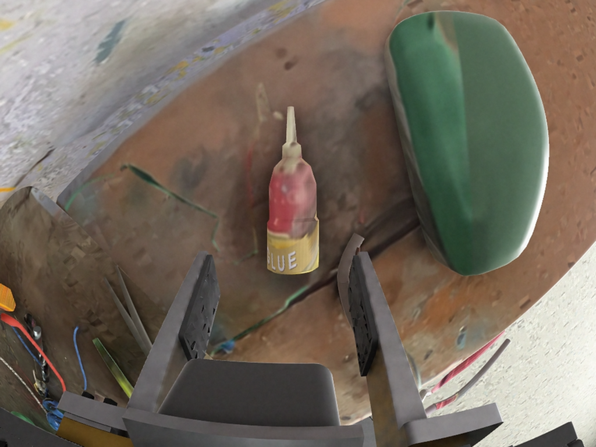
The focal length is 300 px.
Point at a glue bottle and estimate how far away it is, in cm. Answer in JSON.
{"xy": [294, 185], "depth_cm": 17.7}
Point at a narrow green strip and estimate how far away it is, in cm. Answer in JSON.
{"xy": [102, 351], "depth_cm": 21.8}
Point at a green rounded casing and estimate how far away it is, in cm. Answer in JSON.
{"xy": [447, 57], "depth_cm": 14.9}
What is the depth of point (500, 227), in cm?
15.7
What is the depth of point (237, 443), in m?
0.026
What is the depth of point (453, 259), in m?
0.181
